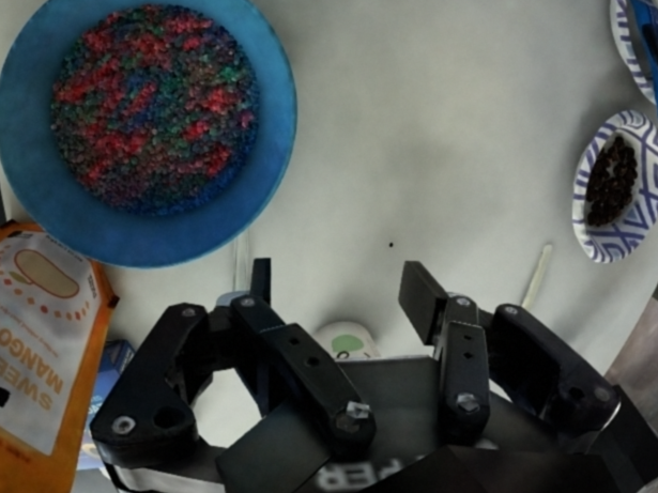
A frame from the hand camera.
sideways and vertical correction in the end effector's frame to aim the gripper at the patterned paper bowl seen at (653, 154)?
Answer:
right 0.336 m; up 0.089 m
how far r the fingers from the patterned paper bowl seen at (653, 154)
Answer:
0.357 m
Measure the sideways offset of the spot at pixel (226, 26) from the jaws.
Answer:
left 0.053 m
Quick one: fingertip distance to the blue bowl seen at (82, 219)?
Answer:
0.163 m
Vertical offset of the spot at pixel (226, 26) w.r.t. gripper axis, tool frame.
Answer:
up 0.124 m
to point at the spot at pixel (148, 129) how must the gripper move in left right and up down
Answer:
left 0.105 m; up 0.065 m
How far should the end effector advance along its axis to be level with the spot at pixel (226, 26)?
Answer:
0.066 m
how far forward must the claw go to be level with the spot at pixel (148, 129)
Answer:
0.079 m
